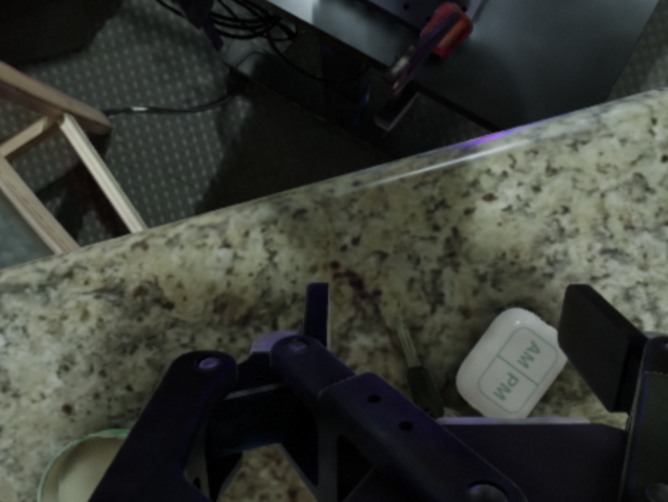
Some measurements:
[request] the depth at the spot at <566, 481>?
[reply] I'd estimate 8.0 centimeters.
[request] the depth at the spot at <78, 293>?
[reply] I'd estimate 29.6 centimeters.
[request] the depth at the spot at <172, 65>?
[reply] I'd estimate 128.0 centimeters.
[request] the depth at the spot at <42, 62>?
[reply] I'd estimate 128.8 centimeters.
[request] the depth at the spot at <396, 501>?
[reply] I'd estimate 7.7 centimeters.
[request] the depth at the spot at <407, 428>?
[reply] I'd estimate 8.6 centimeters.
